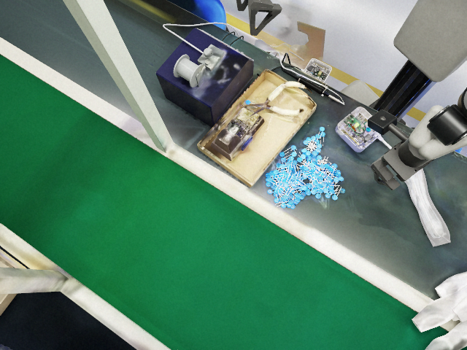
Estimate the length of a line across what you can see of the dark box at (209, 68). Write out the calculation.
Real size ≈ 21.5 cm
Edges: (180, 107), (227, 44)
Apparent size = √((227 − 180)² + (107 − 44)²) = 79 px
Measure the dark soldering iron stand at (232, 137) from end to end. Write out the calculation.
Real size ≈ 13.5 cm
Edges: (220, 153), (251, 115)
Apparent size = √((251 − 220)² + (153 − 115)²) = 49 px
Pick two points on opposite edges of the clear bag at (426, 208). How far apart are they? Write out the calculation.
Real size ≈ 4.2 cm
Edges: (418, 212), (434, 205)
Apparent size = √((434 − 418)² + (212 − 205)²) = 17 px
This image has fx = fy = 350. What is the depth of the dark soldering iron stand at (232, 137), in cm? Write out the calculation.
Depth = focal length × real size ÷ apparent size = 350 × 13.5 ÷ 49 = 96.4 cm
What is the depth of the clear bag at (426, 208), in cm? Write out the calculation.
Depth = focal length × real size ÷ apparent size = 350 × 4.2 ÷ 17 = 86.5 cm
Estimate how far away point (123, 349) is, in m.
0.829
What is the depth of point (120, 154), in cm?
98.1
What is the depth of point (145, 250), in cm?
90.2
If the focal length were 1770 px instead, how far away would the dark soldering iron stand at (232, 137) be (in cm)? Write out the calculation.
Depth = focal length × real size ÷ apparent size = 1770 × 13.5 ÷ 49 = 487.7 cm
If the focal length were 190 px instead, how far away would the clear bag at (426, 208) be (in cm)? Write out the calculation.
Depth = focal length × real size ÷ apparent size = 190 × 4.2 ÷ 17 = 46.9 cm
